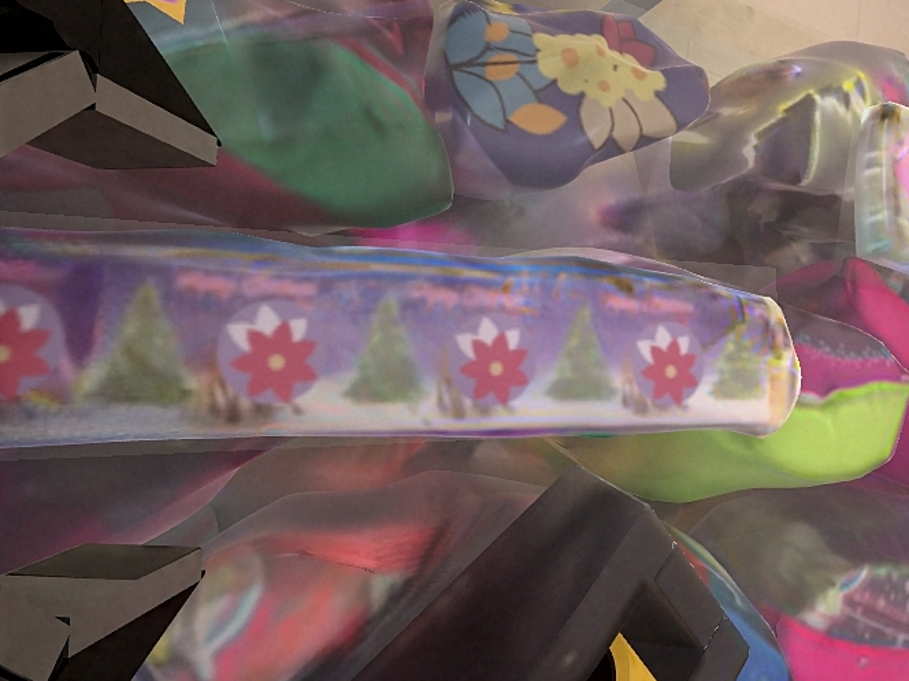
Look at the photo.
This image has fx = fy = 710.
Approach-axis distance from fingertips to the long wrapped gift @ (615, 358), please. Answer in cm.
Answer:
Approx. 6.3 cm.
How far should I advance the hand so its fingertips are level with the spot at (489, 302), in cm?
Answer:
Approx. 4.2 cm.
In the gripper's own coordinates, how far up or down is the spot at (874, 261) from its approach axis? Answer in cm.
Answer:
Up: 3.3 cm.
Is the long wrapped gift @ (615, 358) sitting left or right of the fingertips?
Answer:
Right.
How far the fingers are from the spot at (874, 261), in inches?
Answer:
Approx. 9.3 in.
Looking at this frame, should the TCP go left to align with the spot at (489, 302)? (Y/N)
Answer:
N.
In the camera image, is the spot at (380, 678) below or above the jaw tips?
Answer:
Below.
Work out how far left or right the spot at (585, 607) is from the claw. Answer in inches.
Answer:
Right: 3.5 in.
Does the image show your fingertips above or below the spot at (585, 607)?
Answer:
Above.
